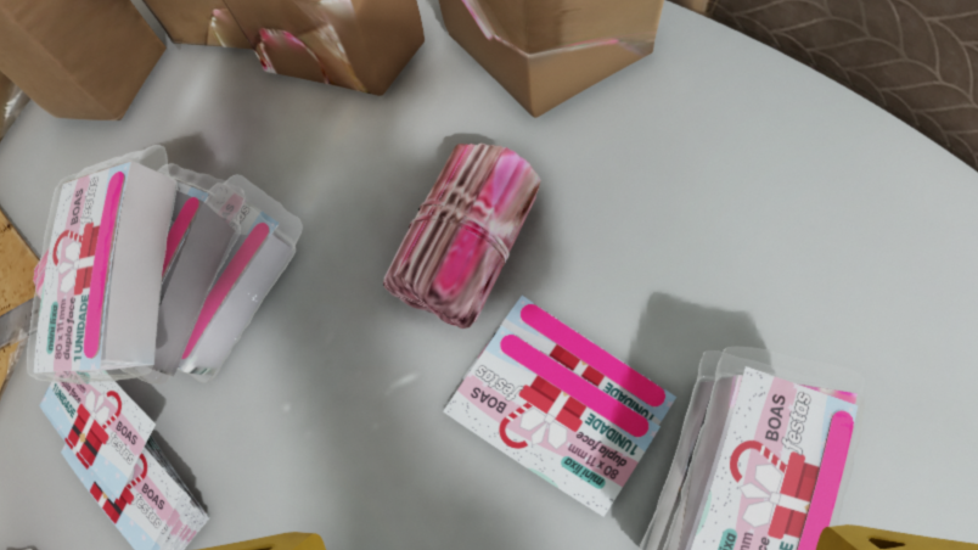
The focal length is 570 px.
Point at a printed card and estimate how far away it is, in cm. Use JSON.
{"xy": [599, 462], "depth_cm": 25.8}
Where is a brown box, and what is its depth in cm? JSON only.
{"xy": [93, 69], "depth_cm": 26.4}
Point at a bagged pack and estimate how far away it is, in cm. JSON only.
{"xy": [742, 537], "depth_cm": 18.3}
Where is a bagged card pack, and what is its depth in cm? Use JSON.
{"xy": [90, 324], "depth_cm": 17.1}
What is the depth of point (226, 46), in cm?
31.9
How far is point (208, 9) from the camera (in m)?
0.28
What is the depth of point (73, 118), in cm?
30.8
